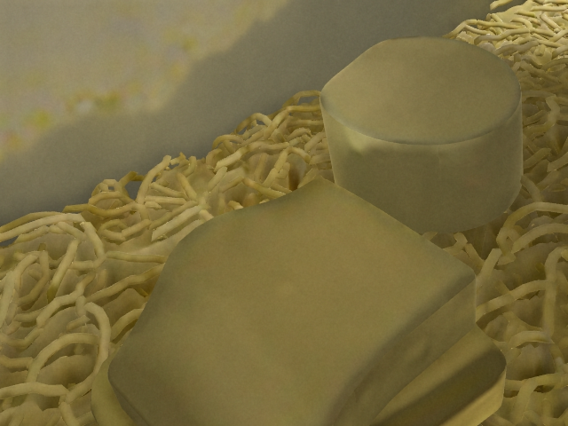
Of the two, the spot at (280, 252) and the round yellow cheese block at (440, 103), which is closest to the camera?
The spot at (280, 252) is closer.

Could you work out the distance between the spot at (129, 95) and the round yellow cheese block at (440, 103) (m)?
About 0.119 m apart.

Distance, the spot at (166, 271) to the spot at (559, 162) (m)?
~0.157 m

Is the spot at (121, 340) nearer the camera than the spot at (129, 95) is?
yes

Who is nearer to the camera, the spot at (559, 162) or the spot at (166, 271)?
I'd say the spot at (166, 271).

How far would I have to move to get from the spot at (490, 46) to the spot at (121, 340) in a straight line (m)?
Around 0.240 m, point to point.

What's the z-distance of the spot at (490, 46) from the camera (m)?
Estimated at 0.372 m.

